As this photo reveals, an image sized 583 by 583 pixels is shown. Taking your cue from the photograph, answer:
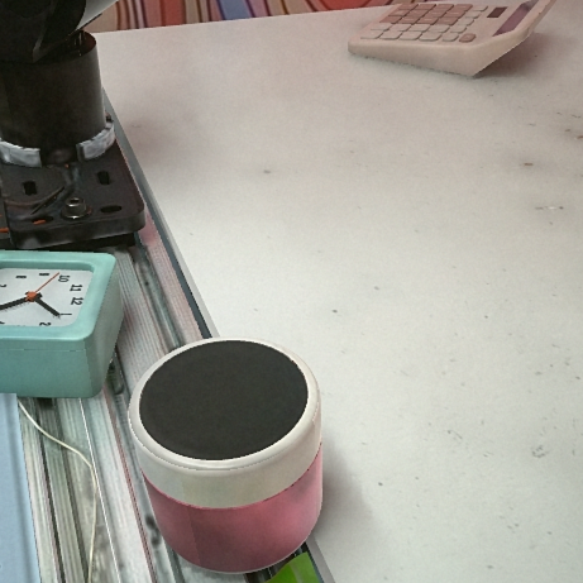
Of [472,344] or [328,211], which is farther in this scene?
[328,211]

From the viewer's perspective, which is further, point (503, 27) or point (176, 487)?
point (503, 27)

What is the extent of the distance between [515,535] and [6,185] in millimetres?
318

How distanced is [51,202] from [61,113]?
5.5 cm

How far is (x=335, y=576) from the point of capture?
273 millimetres

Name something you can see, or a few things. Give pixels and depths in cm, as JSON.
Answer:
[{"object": "pink desk calculator", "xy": [488, 30], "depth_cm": 65.0}, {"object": "light teal alarm clock", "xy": [66, 337], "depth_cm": 32.6}]

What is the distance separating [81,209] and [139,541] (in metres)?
0.195

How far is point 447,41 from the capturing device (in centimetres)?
64.1

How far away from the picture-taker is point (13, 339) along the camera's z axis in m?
0.325

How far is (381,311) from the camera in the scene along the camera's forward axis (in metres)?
0.394

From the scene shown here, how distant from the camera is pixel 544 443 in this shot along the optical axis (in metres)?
0.325

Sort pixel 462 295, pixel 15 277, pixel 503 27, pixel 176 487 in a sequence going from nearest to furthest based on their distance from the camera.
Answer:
1. pixel 176 487
2. pixel 15 277
3. pixel 462 295
4. pixel 503 27

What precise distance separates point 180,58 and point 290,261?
30.1 centimetres

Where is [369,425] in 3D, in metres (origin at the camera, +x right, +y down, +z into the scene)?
(0.032, 0.055, 0.331)

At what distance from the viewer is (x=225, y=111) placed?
579mm

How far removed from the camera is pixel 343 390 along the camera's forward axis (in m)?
0.348

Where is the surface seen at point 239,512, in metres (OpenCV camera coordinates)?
(-0.016, 0.068, 0.250)

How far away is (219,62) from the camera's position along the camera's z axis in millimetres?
655
